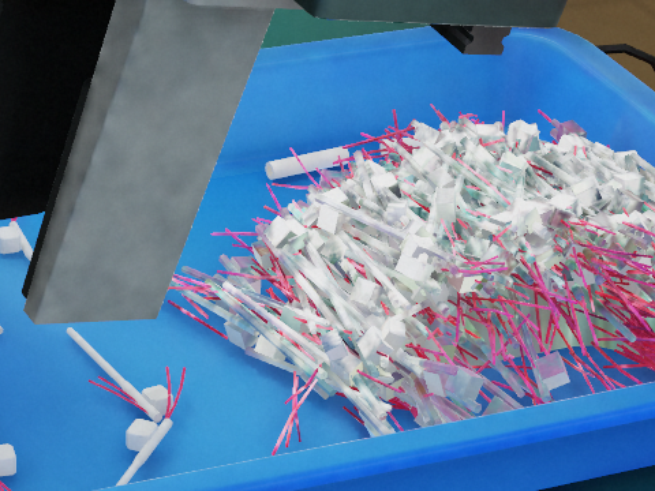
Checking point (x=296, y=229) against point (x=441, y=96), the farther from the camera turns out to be point (x=441, y=96).
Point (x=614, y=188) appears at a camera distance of 0.80 m.
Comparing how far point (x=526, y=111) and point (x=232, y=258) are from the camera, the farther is point (x=526, y=111).
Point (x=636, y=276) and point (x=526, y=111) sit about 0.18 m from each other.
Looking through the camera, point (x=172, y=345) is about 0.78 m away.
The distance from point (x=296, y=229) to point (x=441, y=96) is 0.16 m.
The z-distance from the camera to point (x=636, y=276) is 0.77 m.
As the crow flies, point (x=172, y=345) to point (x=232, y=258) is 0.04 m.
